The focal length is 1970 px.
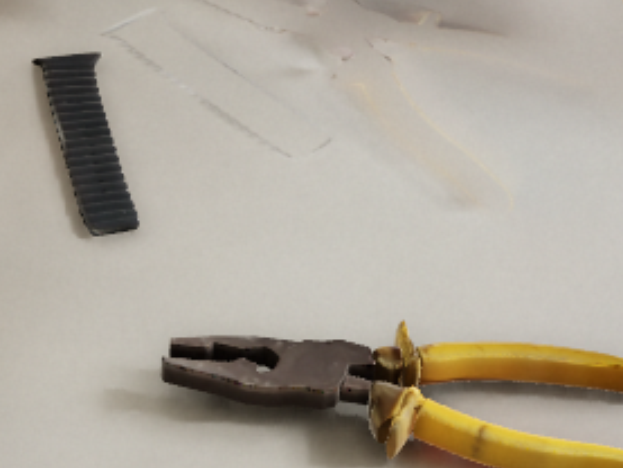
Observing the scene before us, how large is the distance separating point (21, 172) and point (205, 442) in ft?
0.61

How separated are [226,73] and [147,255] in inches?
5.58

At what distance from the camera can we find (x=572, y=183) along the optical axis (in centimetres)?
92.6

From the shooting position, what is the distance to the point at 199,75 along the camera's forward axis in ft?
3.18

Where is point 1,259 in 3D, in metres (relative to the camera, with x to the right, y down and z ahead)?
(-0.134, 0.011, 0.855)

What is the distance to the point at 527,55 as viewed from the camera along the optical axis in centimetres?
100.4

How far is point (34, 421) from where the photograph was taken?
30.90 inches

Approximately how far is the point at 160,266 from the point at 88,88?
12.7 centimetres

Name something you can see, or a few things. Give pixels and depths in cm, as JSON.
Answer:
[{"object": "yellow handled pliers", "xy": [300, 383], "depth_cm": 78.6}, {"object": "long black watch strap", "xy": [70, 79], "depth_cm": 95.0}]

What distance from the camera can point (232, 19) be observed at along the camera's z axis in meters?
1.01

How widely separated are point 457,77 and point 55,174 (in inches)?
8.40

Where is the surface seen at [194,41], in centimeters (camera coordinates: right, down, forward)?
(-5.9, -9.7, 98.9)

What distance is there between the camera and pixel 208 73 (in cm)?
97.0

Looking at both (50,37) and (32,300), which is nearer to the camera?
(32,300)

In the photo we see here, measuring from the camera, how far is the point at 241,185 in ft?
2.97

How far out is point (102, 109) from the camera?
0.94 m
